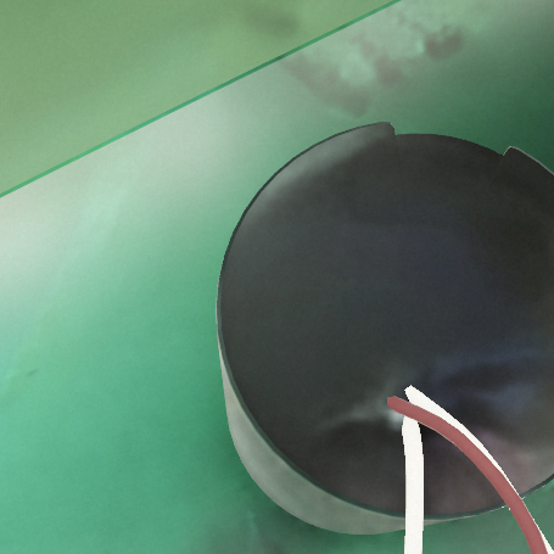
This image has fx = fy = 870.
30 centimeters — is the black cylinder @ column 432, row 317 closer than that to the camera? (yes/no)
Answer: Yes
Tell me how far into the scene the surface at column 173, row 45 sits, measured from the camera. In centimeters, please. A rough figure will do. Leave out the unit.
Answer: 31
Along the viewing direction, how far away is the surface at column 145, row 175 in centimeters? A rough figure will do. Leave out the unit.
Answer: 27
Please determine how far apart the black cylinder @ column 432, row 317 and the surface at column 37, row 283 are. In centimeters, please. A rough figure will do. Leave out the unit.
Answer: 14
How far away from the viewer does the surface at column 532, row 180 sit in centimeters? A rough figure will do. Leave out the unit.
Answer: 17
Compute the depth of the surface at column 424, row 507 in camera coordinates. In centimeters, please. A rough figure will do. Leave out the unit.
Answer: 15
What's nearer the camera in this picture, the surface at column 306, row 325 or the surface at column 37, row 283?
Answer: surface at column 306, row 325
